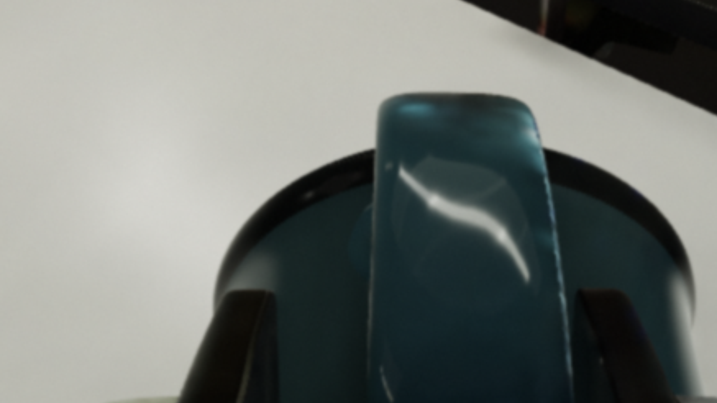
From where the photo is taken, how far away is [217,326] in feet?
0.424

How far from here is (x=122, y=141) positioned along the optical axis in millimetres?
365

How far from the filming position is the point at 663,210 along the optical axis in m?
0.321

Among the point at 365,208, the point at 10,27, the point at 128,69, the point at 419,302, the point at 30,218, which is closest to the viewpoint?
the point at 419,302

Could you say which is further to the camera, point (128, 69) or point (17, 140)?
point (128, 69)

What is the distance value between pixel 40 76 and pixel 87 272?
11.9 cm

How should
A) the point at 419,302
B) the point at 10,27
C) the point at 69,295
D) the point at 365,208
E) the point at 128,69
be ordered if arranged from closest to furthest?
the point at 419,302 → the point at 365,208 → the point at 69,295 → the point at 128,69 → the point at 10,27

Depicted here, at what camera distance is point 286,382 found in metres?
0.164

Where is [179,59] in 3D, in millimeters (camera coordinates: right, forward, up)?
(-71, 404, 57)

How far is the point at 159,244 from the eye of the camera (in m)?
0.322

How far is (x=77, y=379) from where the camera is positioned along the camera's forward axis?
0.283 meters

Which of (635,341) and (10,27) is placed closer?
(635,341)

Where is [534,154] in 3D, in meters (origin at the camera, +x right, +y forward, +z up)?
(0.024, 0.136, 0.006)

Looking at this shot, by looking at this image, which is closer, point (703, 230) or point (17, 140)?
point (703, 230)

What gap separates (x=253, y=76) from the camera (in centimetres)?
39.3

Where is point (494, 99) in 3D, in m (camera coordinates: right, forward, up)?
(0.020, 0.150, 0.015)

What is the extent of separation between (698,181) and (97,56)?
23.7cm

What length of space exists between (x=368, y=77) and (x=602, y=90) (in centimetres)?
8.9

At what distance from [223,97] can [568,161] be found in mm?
219

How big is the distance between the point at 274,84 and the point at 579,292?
0.265m

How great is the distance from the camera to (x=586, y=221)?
18.0 centimetres

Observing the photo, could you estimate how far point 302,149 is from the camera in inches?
14.00
